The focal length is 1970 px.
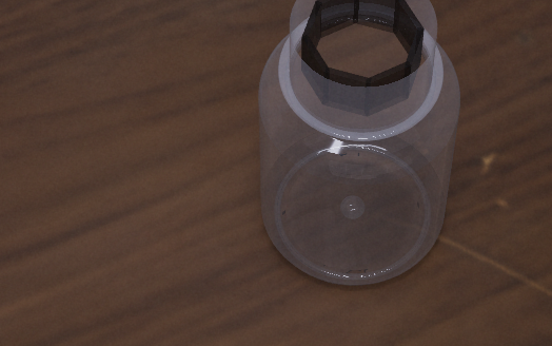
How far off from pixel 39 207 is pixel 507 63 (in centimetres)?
12.7

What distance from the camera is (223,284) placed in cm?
48.0

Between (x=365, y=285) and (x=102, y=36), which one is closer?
(x=365, y=285)

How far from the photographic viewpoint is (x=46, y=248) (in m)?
0.485

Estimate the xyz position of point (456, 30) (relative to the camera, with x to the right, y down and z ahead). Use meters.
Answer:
(0.048, -0.038, 0.519)

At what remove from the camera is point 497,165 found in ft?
1.632

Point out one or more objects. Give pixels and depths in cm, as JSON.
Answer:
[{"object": "clear medicine bottle", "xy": [355, 35], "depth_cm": 46.5}]

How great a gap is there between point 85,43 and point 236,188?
0.196 feet

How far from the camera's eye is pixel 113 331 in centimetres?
47.3

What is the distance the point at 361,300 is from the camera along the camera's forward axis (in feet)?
1.567

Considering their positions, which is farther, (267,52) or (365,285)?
(267,52)

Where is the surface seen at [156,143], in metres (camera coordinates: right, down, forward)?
(-0.030, -0.007, 0.501)

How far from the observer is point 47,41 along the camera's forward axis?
0.518 metres

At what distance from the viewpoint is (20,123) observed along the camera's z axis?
504 mm

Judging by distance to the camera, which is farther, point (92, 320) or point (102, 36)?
point (102, 36)

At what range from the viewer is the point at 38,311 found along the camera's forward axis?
0.476m

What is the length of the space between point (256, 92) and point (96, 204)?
0.052m

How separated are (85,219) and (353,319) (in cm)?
7.1
